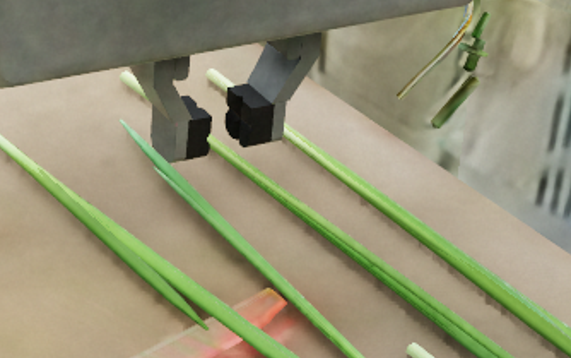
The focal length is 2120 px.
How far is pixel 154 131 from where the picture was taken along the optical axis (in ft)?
2.458

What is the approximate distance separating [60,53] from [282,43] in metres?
0.094

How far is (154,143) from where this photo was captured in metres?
0.751

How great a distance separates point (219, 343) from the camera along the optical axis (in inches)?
27.60

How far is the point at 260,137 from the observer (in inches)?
29.79

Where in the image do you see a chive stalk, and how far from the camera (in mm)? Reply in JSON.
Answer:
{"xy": [339, 341], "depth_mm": 705}

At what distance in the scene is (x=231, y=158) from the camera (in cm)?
80.8

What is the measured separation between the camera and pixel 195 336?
704 mm

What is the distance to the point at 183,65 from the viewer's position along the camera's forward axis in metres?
0.722

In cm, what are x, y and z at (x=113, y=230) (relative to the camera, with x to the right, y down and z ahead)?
(-6.1, 1.8, 75.6)

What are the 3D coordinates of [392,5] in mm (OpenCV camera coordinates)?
(37, -61, 747)

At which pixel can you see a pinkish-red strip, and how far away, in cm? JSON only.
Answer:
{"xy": [183, 348], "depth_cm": 69.7}

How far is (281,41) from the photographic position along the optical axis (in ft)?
2.444
